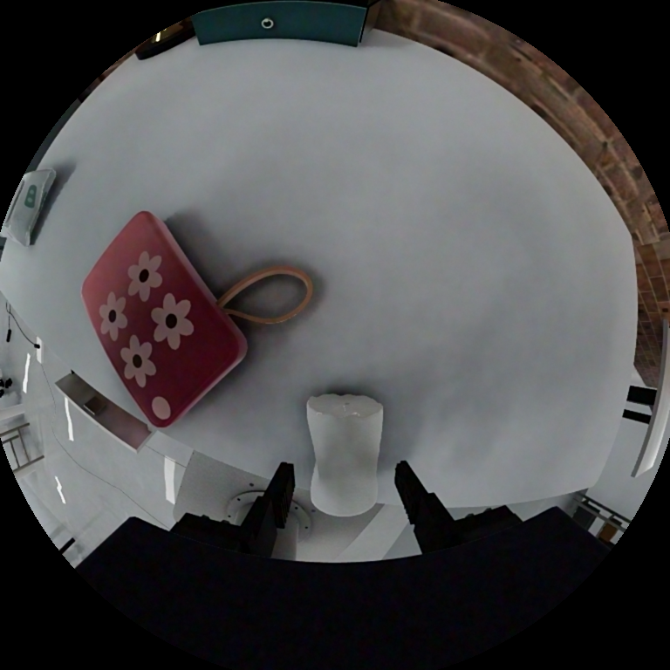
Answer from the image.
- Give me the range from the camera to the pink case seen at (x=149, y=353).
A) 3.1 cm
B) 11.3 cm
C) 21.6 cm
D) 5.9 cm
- B
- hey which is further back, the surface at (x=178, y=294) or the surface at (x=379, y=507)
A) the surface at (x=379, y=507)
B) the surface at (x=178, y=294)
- A
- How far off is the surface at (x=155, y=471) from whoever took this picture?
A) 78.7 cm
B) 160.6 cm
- A
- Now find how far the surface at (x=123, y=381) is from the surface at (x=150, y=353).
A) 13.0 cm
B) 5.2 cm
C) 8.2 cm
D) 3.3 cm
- D
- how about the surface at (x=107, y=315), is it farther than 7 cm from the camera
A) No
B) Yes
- B
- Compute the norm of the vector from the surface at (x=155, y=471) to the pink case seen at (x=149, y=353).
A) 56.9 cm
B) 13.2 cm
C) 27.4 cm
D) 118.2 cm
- D
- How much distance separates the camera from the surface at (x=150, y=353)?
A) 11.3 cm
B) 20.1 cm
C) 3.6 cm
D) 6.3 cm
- A
